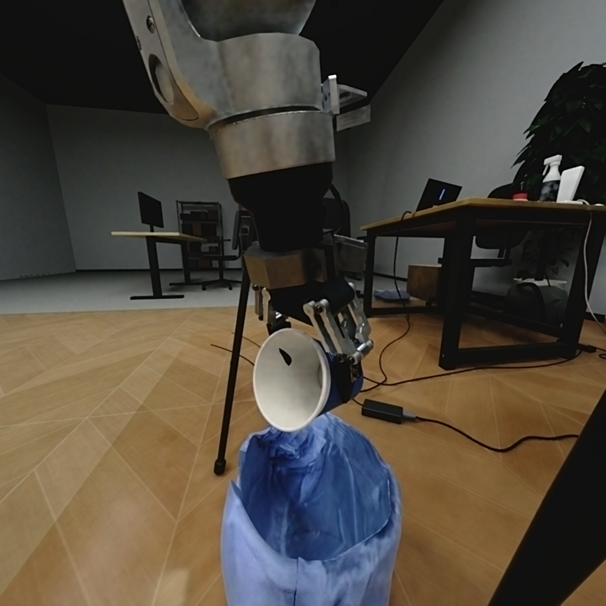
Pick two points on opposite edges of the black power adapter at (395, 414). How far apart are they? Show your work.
Physical span ≈ 16.7 cm
Endpoints: (362, 406), (415, 419)
Span in the image = √((415 − 362)² + (419 − 406)²) = 55 px
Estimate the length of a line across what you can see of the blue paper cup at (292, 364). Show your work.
Physical span ≈ 8.5 cm
Endpoints: (286, 327), (303, 428)
Span in the image = √((303 − 286)² + (428 − 327)²) = 102 px
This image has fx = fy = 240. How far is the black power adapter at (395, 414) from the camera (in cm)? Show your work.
Distance = focal length × physical span / span in the image = 240 × 16.7 / 55 = 72.9 cm
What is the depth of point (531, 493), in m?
0.550
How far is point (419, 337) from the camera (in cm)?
156.0
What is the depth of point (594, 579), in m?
0.407
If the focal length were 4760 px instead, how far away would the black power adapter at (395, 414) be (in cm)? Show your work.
Distance = focal length × physical span / span in the image = 4760 × 16.7 / 55 = 1445.3 cm
